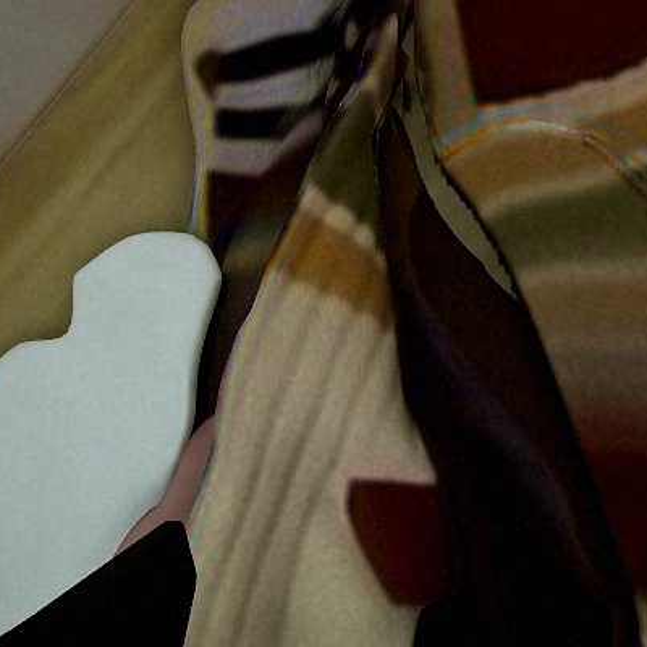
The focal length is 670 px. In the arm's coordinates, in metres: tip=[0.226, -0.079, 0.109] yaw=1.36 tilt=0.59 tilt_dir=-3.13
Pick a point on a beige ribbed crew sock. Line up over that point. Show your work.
Beige ribbed crew sock: pixel (329, 439)
Going straight down, the gripper lands at: (484, 476)
Offset right in the image ≈ -0.038 m
Offset up in the image ≈ 0.011 m
Image right, in the arm's axes = (cos(yaw), sin(yaw)) = (cos(1.36), sin(1.36)) = (0.209, 0.978)
Image up, in the arm's axes = (-sin(yaw), cos(yaw)) = (-0.978, 0.209)
Move = offset right × image right + offset up × image up = -0.038 × (0.209, 0.978) + 0.011 × (-0.978, 0.209) = (-0.019, -0.035) m
Target = tip + move = (0.226, -0.079) + (-0.019, -0.035) = (0.207, -0.114) m
Length of the move = √((-0.019)² + (-0.035)²) = 0.040 m
Already lined up (within 0.02 m)? 0.040 ≥ 0.02, so no
